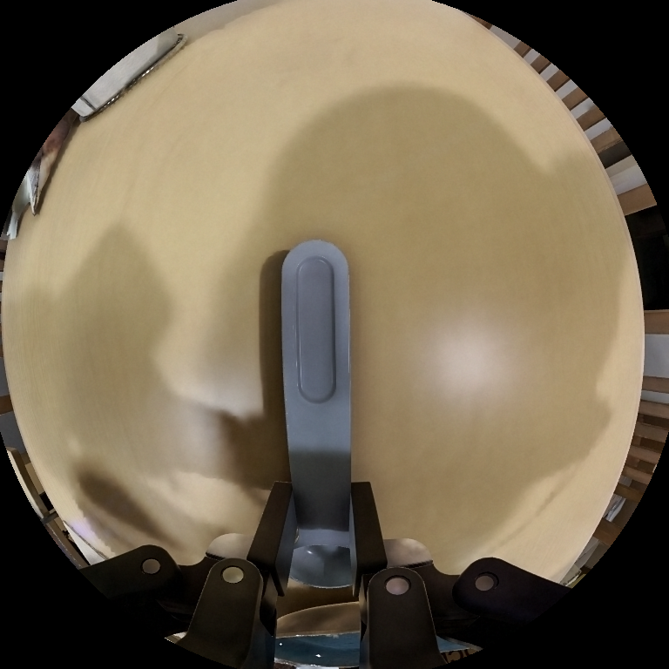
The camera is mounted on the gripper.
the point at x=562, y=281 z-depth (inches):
3
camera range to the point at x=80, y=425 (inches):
3
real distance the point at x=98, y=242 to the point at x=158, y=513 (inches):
7
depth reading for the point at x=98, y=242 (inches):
3
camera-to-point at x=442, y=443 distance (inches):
3
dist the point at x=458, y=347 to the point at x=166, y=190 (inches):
6
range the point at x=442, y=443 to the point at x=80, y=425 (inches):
9
